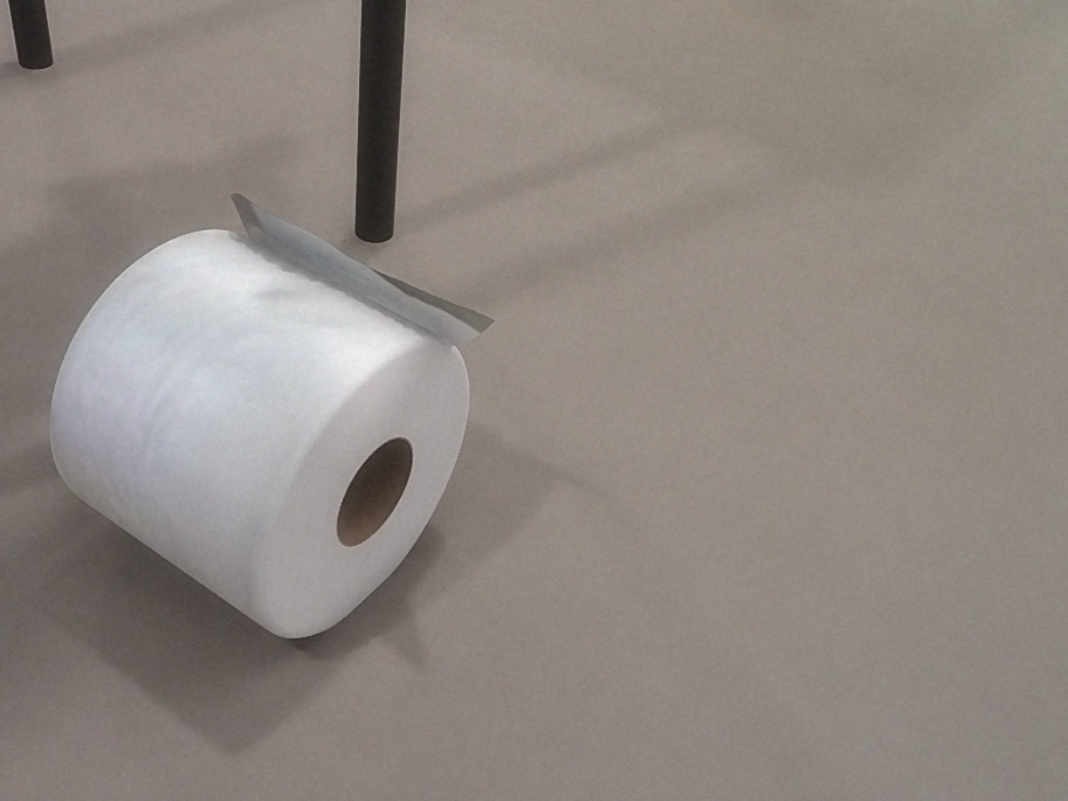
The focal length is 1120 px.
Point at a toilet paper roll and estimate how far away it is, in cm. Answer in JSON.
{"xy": [286, 468], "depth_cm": 34.4}
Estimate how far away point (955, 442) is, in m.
0.539
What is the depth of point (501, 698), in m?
0.398
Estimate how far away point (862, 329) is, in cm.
60.8
